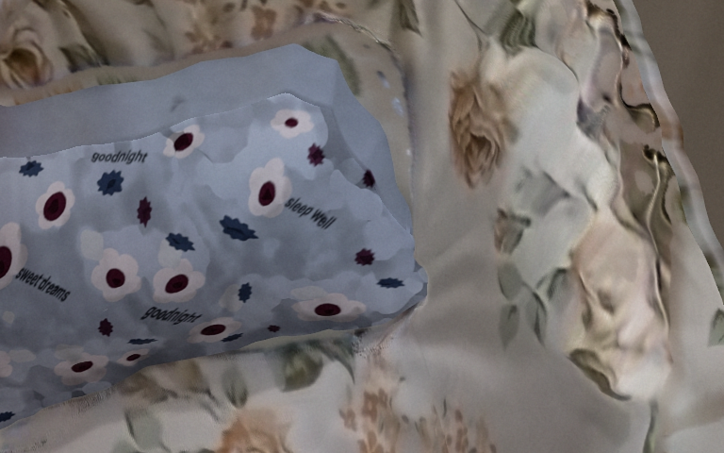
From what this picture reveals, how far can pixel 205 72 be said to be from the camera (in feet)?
7.827

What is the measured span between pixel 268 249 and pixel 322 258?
62 mm

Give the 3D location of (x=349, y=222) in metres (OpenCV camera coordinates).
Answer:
(-0.014, -0.005, 2.380)

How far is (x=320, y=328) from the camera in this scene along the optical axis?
2.466 m

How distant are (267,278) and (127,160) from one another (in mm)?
198

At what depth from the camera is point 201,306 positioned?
2386 mm

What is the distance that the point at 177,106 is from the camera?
2362 mm

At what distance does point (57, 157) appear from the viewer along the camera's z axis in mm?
2337

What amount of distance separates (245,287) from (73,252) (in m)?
0.190

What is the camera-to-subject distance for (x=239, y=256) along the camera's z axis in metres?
2.363

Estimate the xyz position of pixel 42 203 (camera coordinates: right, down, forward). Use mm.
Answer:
(-337, -24, 2334)

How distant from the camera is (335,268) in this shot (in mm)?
2394

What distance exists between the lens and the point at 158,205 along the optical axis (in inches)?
92.27

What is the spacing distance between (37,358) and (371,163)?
1.371 ft

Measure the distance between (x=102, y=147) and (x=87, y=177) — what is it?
0.117 ft

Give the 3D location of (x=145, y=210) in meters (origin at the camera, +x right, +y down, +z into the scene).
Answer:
(-0.229, -0.016, 2.343)

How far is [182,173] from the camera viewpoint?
7.692 feet

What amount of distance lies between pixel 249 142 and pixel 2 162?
0.262 m
